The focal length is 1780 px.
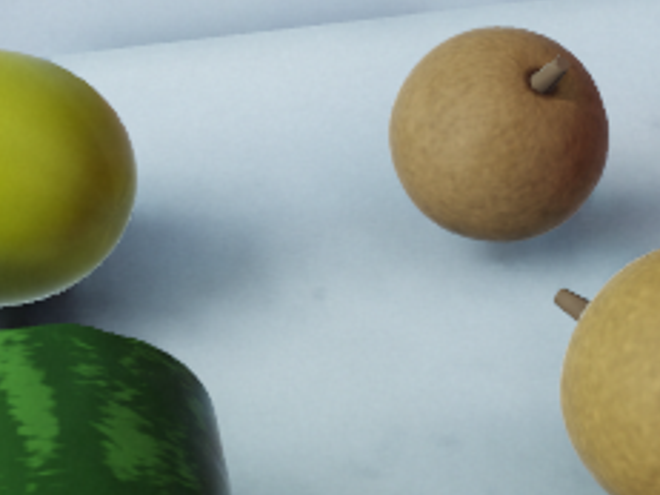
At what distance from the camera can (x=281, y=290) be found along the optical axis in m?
0.218

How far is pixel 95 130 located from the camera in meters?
0.198

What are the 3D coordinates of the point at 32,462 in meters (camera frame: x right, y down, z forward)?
(-0.024, 0.017, 0.142)

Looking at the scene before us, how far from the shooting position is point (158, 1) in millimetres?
272

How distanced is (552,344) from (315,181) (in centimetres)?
4.5

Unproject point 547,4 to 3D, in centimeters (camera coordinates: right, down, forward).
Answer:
(3.6, -4.0, 29.9)

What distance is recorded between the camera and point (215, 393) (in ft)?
0.652

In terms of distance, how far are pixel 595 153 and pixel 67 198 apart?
0.065 metres

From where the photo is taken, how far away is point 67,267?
196 mm

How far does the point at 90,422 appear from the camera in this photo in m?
0.147

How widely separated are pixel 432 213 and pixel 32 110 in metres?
0.053

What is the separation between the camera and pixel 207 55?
0.272m

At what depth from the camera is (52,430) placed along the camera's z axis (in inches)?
5.73

